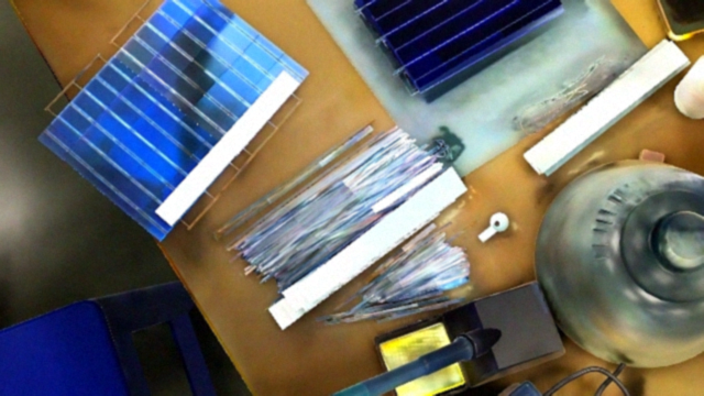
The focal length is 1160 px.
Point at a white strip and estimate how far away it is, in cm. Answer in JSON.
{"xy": [393, 232], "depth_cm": 107.6}
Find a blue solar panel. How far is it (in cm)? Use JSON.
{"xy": [144, 124], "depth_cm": 111.5}
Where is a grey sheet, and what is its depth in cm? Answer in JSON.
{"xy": [553, 50], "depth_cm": 112.7}
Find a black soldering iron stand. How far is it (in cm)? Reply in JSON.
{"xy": [526, 329], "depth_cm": 102.4}
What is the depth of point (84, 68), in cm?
113.1
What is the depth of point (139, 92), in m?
1.123
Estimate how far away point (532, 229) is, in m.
1.088
